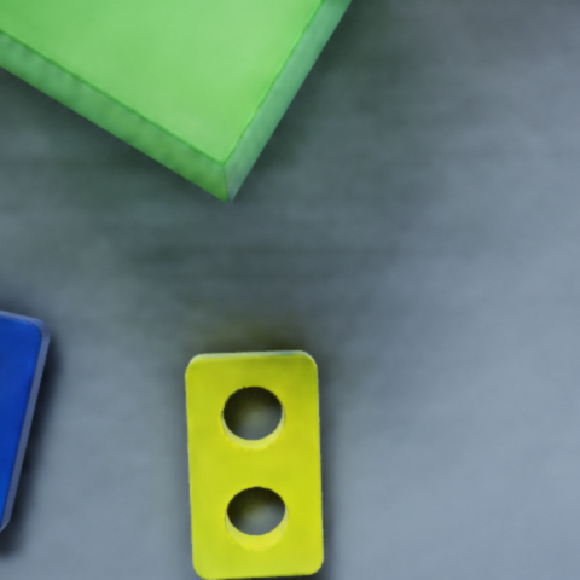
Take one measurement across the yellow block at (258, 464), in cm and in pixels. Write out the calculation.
True size ≈ 2.6 cm
Opposite edges: (188, 467), (319, 462)
Size in pixels = √((319 − 188)² + (467 − 462)²) = 131 px
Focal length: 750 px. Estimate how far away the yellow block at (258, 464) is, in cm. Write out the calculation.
Depth = focal length × true size / size in pixels = 750 × 2.6 / 131 = 14.9 cm
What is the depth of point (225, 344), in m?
0.155
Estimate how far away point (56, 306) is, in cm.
15.3
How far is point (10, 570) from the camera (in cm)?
15.5
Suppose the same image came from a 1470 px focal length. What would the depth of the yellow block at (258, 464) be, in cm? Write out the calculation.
Depth = focal length × true size / size in pixels = 1470 × 2.6 / 131 = 29.2 cm
